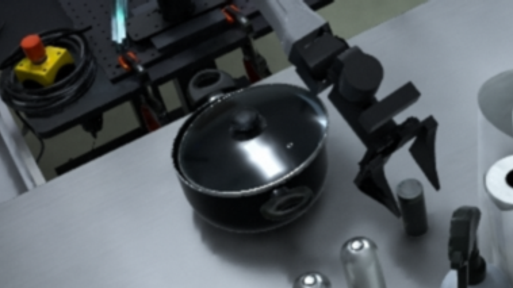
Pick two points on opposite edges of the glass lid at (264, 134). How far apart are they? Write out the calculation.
Physical size ≈ 24.6 cm
Edge pixels: (183, 175), (324, 105)
Apparent size = √((324 − 183)² + (175 − 105)²) = 157 px
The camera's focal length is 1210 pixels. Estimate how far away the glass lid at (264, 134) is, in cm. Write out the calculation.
Distance from the camera = focal length × physical size / apparent size = 1210 × 24.6 / 157 = 189.6 cm
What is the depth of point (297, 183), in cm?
185.0
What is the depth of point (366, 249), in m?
1.567
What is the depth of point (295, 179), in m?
1.843
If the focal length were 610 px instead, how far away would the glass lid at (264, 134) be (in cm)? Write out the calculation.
Distance from the camera = focal length × physical size / apparent size = 610 × 24.6 / 157 = 95.6 cm
